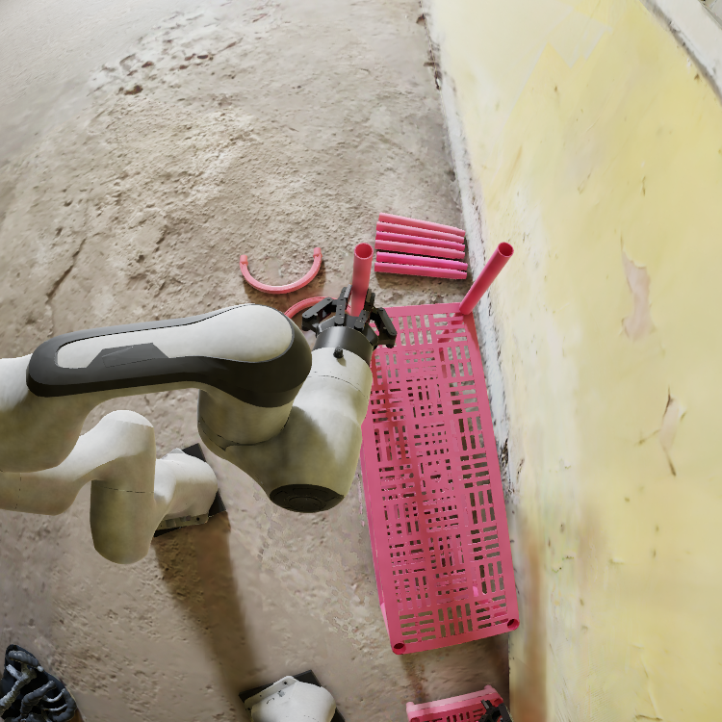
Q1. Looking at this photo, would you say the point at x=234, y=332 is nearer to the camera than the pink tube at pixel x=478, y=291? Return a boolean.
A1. True

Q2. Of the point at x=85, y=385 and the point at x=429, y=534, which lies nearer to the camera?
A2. The point at x=85, y=385.

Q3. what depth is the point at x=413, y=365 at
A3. 0.738 m.

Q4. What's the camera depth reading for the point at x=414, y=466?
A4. 0.693 m.

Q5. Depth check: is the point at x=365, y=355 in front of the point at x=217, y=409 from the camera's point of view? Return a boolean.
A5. False

